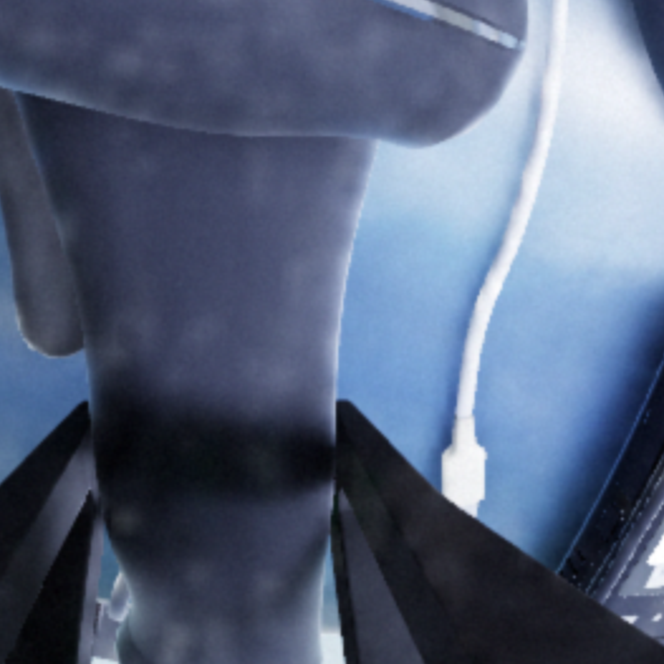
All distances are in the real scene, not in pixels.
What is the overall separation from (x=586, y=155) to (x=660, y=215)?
2.7 cm

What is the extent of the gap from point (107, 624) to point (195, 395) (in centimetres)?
109.2

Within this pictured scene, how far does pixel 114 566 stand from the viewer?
0.185 m

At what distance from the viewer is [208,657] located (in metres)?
0.111

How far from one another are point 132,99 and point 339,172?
0.026 meters

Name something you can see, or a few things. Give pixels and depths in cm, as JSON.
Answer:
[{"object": "cable plug", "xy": [470, 478], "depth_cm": 17.4}]

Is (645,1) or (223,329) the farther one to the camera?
(645,1)

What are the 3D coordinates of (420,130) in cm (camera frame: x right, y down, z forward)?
(0.9, -1.9, 6.4)

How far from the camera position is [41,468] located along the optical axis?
0.081m

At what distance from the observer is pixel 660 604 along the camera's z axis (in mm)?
180

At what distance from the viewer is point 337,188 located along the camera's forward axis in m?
0.071

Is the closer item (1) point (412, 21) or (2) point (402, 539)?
(1) point (412, 21)

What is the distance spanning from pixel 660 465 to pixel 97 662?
1.585 m

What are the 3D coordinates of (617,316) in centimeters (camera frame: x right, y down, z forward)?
(7.2, -0.2, 16.6)

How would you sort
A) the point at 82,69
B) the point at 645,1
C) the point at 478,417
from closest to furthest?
the point at 82,69 → the point at 645,1 → the point at 478,417

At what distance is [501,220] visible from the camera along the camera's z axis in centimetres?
15.0

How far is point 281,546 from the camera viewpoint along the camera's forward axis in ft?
0.324

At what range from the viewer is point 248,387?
3.22 inches
